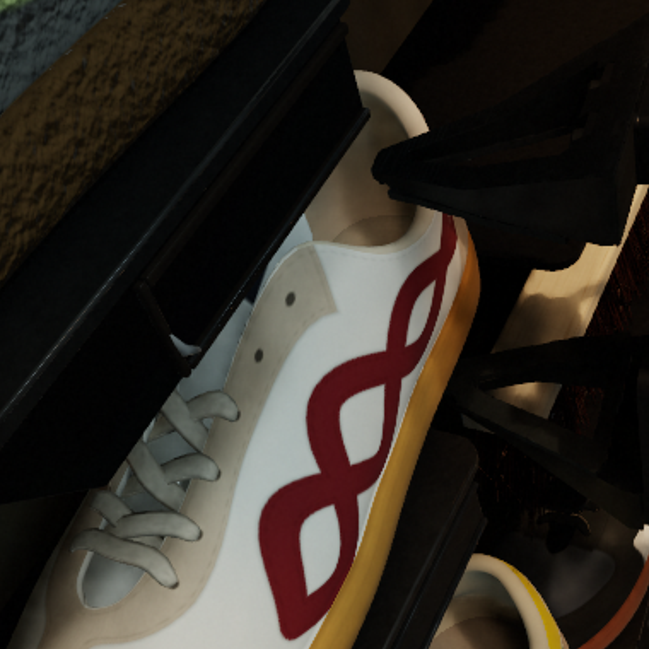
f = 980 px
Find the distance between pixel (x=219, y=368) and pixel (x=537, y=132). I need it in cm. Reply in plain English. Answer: Around 11.0 cm.
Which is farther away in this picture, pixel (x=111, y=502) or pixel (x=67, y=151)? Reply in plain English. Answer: Pixel (x=111, y=502) is farther.
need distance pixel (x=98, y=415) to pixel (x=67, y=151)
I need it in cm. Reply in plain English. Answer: Around 4.4 cm, point to point.
